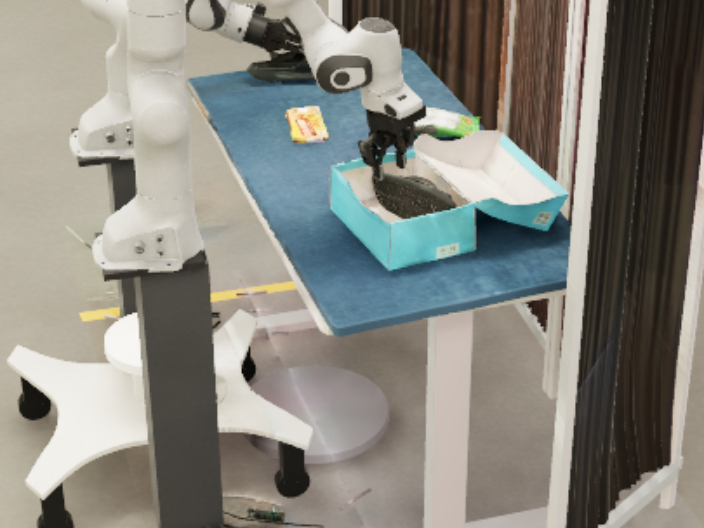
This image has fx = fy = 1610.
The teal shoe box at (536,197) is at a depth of 3.38m.
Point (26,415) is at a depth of 3.96m.
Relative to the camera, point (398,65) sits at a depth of 3.16m.
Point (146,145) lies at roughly 3.05m from the camera.
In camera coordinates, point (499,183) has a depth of 3.49m.
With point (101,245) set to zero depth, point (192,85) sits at 0.69m.
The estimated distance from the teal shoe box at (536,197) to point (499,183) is 0.13m.
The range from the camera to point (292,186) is 3.50m.
